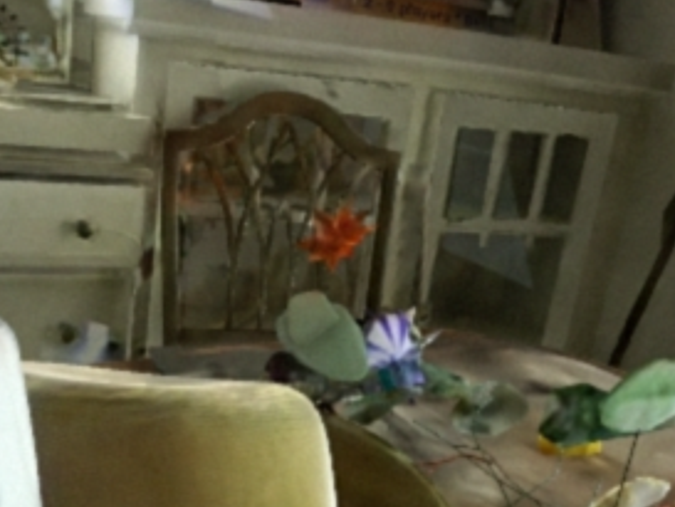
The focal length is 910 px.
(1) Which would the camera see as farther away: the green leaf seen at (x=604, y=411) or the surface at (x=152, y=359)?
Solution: The surface at (x=152, y=359)
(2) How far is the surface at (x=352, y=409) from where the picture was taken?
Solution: 19.5 inches
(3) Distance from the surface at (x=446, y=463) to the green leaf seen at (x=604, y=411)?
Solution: 5.9 inches
